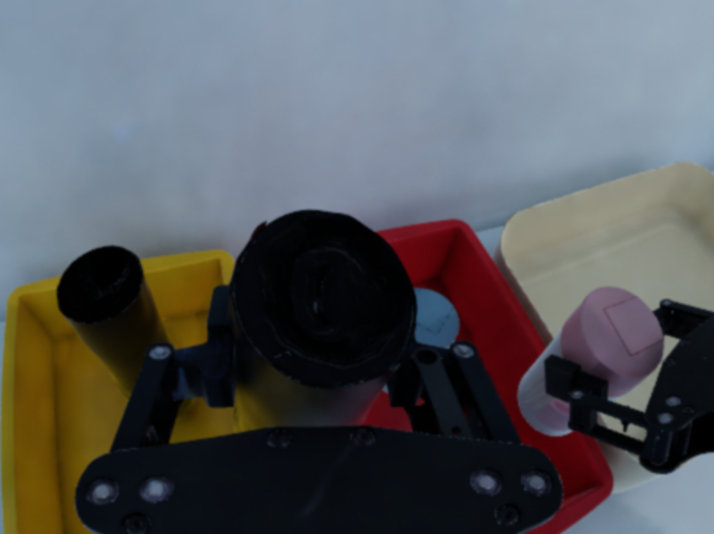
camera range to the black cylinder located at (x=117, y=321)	21 cm
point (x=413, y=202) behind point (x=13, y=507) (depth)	20 cm
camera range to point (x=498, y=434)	10 cm
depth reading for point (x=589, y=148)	44 cm
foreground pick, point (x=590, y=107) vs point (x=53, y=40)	Point (x=53, y=40)
